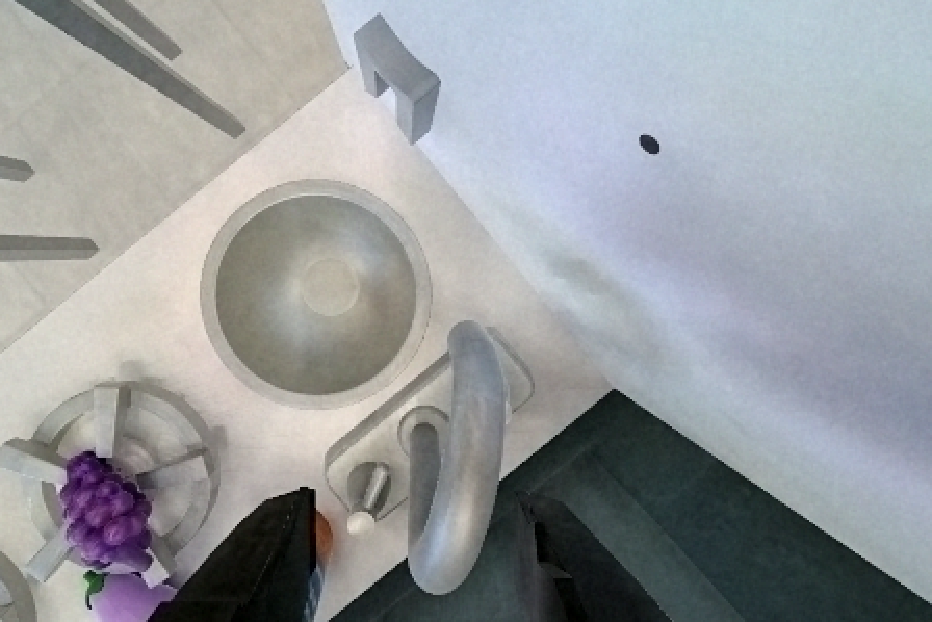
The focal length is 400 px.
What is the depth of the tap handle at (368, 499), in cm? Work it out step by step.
Real size ≈ 4.3 cm
Opposite edges: (368, 462), (368, 536)
Size in the image = 536 - 462 = 74 px
Depth = focal length · real size / size in the image = 400 · 4.3 / 74 = 23.2 cm
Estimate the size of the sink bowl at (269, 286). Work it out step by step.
Real size ≈ 16.2 cm
Opposite edges: (212, 346), (417, 243)
Size in the image = √((417 - 212)² + (346 - 243)²) = 229 px
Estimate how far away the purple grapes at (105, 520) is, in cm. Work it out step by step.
Real size ≈ 6.5 cm
Opposite edges: (103, 458), (107, 567)
Size in the image = √((107 - 103)² + (567 - 458)²) = 109 px
Depth = focal length · real size / size in the image = 400 · 6.5 / 109 = 23.9 cm
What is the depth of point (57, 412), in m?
0.276
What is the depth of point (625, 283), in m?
0.140
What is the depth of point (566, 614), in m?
0.069
